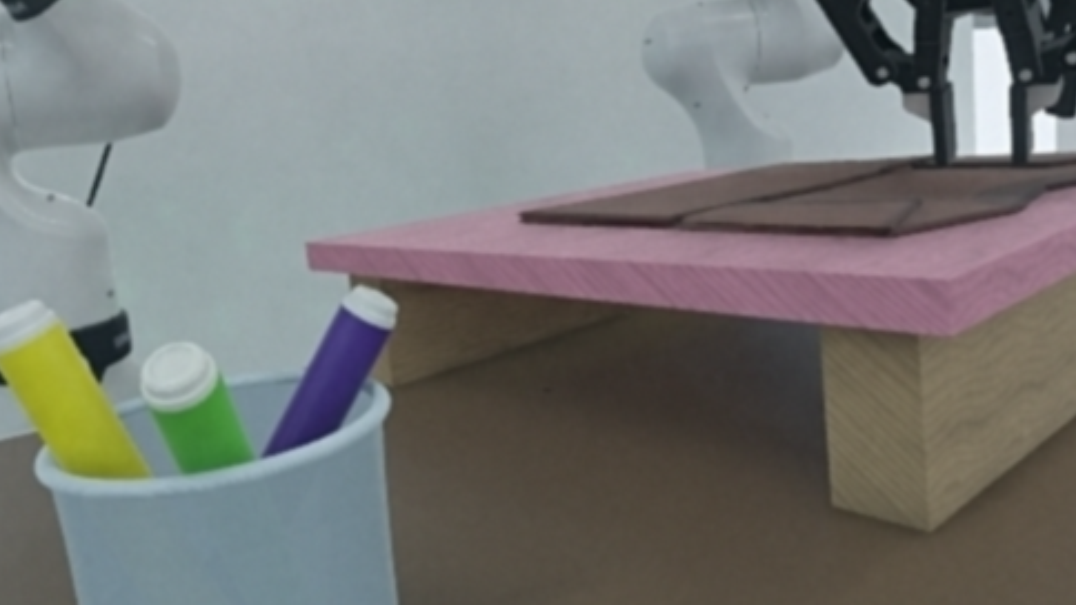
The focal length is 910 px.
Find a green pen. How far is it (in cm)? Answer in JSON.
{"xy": [203, 421], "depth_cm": 19.8}
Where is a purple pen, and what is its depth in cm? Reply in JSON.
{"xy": [361, 334], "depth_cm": 25.3}
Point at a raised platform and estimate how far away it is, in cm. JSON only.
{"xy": [1052, 312], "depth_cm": 42.2}
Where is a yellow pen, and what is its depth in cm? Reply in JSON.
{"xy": [58, 381], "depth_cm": 21.4}
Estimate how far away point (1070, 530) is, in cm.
33.6
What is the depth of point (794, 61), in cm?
109.1
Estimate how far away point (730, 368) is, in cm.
58.6
